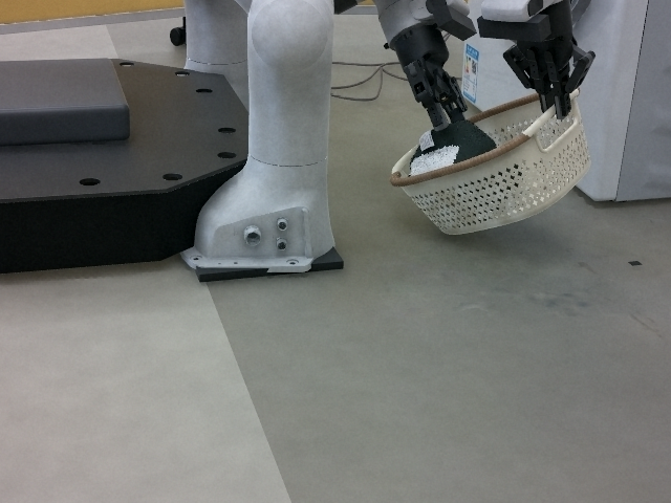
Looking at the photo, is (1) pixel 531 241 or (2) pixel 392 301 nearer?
(2) pixel 392 301

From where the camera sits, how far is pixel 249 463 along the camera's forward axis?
1.13 metres

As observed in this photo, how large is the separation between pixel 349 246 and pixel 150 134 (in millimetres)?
336

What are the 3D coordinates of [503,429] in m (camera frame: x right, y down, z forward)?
(0.184, 0.194, 1.207)

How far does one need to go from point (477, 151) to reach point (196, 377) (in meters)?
0.56

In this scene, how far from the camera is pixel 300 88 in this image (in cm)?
142.5

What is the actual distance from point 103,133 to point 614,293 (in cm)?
75.3

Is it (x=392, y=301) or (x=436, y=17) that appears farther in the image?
(x=436, y=17)

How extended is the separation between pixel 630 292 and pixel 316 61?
0.54 meters

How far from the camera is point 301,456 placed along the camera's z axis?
1.15 metres

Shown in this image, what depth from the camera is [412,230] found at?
1684mm

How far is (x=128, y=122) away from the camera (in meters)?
1.58

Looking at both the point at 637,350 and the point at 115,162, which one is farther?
the point at 115,162

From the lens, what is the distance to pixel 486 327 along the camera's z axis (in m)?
1.42

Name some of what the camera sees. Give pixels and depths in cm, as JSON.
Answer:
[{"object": "laundry basket", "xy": [570, 149], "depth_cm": 153.4}]

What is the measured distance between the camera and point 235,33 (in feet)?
6.27

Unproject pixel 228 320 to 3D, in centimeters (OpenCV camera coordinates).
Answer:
(-13.6, 8.7, 140.3)

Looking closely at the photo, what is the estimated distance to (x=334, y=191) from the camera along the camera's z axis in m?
1.81
